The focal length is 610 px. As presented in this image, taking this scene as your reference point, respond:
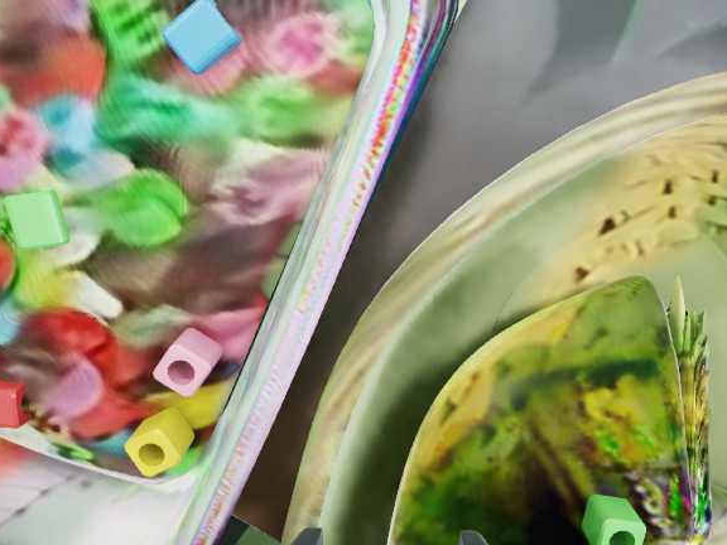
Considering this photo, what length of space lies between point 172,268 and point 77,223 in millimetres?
22

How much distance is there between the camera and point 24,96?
0.137 meters

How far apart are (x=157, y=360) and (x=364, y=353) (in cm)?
5.8

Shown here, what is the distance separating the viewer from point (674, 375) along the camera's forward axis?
14.8 centimetres

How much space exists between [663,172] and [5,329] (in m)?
0.182

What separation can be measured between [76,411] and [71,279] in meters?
0.035

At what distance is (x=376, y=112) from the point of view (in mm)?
115

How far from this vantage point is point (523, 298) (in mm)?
201

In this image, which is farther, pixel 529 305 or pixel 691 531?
pixel 529 305

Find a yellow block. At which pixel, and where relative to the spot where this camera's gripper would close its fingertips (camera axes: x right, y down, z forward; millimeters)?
(159, 454), offset (-56, -3, 55)

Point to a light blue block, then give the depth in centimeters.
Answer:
[211,42], 12.7 centimeters

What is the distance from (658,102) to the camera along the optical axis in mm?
111

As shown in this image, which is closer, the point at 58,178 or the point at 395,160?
the point at 58,178

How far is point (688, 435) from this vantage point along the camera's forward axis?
0.152 metres

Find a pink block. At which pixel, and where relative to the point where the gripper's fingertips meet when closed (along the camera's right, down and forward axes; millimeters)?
(195,365), offset (-44, -27, 42)

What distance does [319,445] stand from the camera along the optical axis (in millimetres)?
137

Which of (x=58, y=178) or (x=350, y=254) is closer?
(x=58, y=178)

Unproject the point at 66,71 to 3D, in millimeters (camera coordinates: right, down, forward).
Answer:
(-65, -45, 141)

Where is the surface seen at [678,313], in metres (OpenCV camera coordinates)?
(0.085, 0.011, 0.159)

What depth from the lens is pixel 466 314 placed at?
19.9 cm

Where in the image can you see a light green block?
(34, 231)
